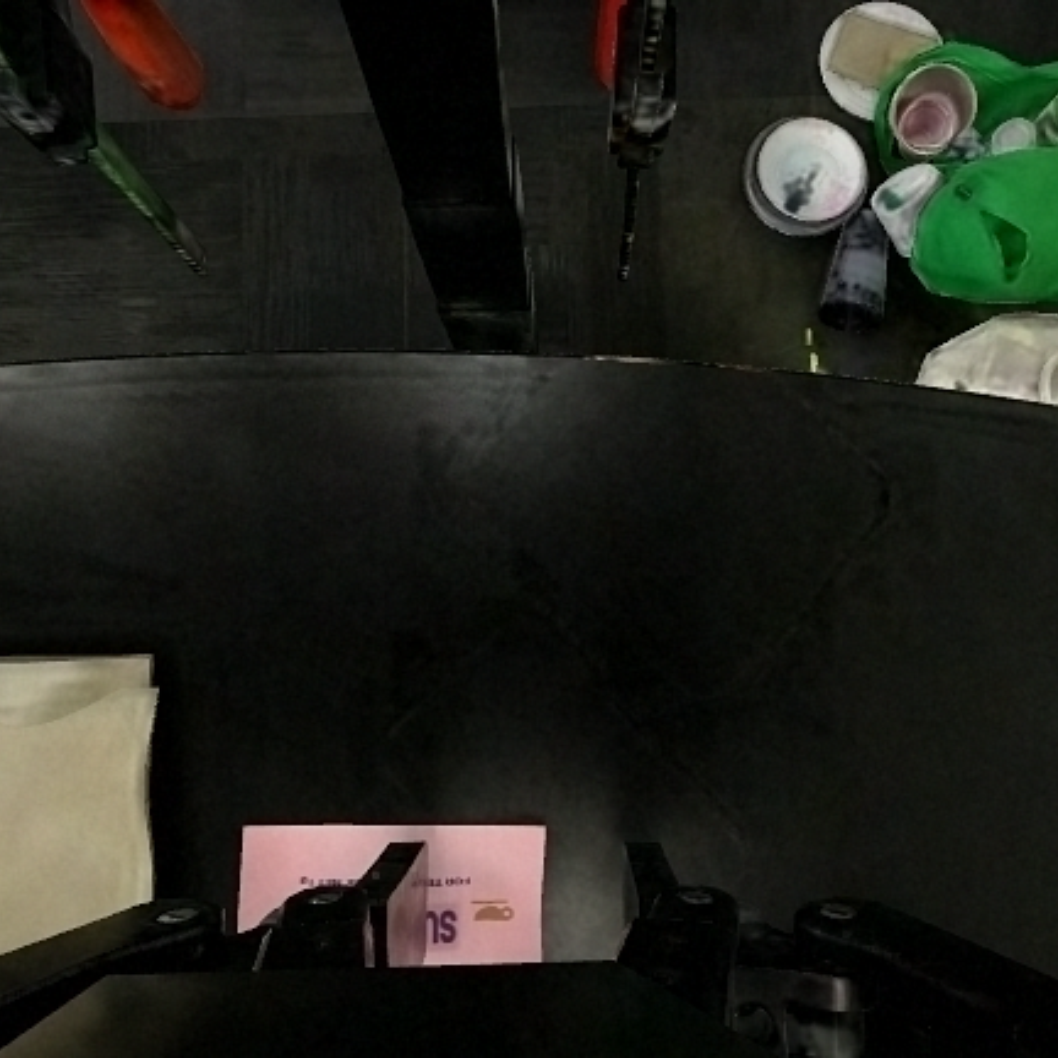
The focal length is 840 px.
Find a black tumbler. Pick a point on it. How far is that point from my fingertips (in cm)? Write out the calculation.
Where the fingertips would meet: pixel (524, 895), depth ≈ 16.2 cm
Black tumbler: pixel (855, 307), depth ≈ 120.9 cm
Forward = object depth − fingertip depth = 120.9 − 16.2 = 104.7 cm
Right of the fingertips ≈ 42.9 cm
Down from the fingertips ≈ -39.0 cm
Total distance = √(forward² + right² + down²) = √(104.7² + 42.9² + (-39.0)²) = 119.7 cm
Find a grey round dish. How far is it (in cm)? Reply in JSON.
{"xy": [802, 226], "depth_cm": 121.7}
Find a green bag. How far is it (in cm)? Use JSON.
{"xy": [1049, 224], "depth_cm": 104.5}
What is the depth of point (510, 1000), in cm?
3.3
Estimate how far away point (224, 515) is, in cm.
18.2
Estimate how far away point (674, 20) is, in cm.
28.3
